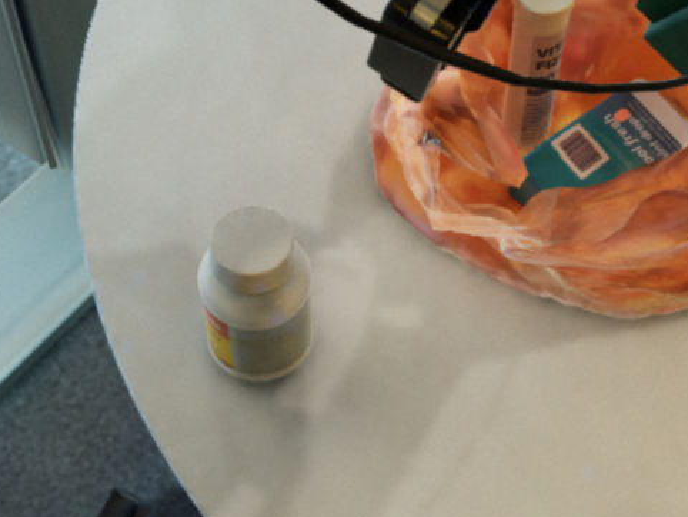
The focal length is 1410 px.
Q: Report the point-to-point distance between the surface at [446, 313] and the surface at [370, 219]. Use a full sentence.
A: The Euclidean distance from the surface at [446, 313] to the surface at [370, 219] measures 2.9 inches.
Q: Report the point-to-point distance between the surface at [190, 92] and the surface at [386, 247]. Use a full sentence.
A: The Euclidean distance from the surface at [190, 92] to the surface at [386, 247] measures 6.2 inches.
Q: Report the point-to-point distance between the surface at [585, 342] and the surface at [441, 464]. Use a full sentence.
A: The Euclidean distance from the surface at [585, 342] to the surface at [441, 464] measures 4.1 inches.
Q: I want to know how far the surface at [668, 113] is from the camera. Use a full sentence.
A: The camera sees the surface at [668, 113] at a depth of 30.6 inches.
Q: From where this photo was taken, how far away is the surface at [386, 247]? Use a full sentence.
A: Measured from the camera, the surface at [386, 247] is 30.4 inches away.
